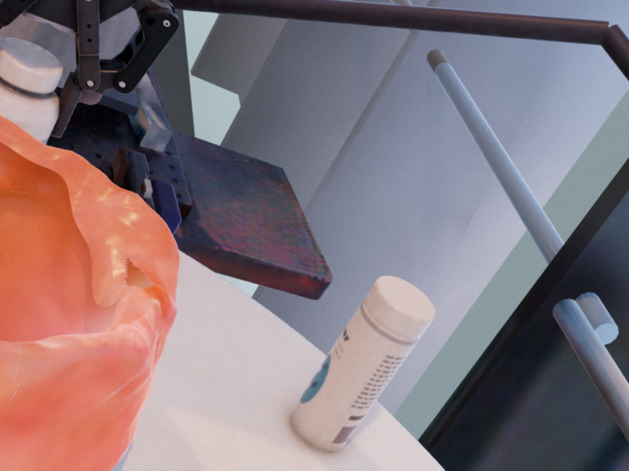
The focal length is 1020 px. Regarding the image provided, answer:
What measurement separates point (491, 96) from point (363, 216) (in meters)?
0.404

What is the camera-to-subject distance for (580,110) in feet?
7.621

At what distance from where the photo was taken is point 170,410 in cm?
61.2

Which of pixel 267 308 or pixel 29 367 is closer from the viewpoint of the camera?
pixel 29 367

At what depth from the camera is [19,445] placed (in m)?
0.381

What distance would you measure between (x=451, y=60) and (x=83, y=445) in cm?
188.7

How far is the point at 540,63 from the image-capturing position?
2240 millimetres

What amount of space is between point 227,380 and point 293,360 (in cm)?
7.2

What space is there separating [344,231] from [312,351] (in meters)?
1.656

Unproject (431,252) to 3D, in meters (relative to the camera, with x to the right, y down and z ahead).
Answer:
(0.285, 0.041, 2.474)

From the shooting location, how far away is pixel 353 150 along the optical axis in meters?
2.283

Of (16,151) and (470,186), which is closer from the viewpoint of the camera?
(16,151)

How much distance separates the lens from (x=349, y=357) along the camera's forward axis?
625 millimetres

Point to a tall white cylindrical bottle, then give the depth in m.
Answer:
(343, 403), 0.635 m

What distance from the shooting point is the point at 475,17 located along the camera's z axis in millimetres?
1093

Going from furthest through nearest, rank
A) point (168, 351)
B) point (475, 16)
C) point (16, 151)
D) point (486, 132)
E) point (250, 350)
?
point (486, 132), point (475, 16), point (250, 350), point (168, 351), point (16, 151)

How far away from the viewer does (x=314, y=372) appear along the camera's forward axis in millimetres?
725

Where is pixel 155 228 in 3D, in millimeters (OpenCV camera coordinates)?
(-75, -3, 485)
